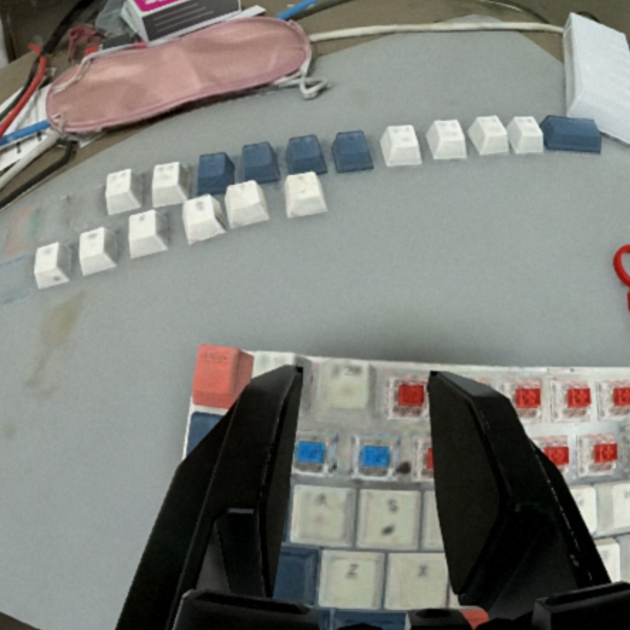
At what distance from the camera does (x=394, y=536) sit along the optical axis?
11.4 cm

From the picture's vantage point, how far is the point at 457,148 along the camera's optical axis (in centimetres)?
20.3

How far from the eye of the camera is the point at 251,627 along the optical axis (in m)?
0.024

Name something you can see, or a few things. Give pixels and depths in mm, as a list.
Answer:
- pink sleep mask (195, 78): 227 mm
- white keycap (208, 215): 187 mm

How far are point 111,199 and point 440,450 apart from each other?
182mm

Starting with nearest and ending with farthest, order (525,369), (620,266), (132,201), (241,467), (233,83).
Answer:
(241,467)
(525,369)
(620,266)
(132,201)
(233,83)

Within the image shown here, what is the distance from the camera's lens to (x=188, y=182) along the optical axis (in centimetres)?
20.5

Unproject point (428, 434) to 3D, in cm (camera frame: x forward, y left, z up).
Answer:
(13.7, -3.6, -3.8)

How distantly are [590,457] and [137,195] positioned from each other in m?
0.217

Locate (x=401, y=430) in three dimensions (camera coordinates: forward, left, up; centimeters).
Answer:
(13.8, -2.7, -3.7)

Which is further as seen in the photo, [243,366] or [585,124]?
[585,124]

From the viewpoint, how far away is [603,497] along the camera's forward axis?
11.5cm

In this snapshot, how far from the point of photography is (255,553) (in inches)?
2.26

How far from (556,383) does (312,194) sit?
0.124 m

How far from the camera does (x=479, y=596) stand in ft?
0.205

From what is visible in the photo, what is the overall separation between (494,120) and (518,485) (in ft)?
0.672

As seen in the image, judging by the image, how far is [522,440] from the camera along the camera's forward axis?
6.4cm

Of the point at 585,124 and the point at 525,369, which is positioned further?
the point at 585,124
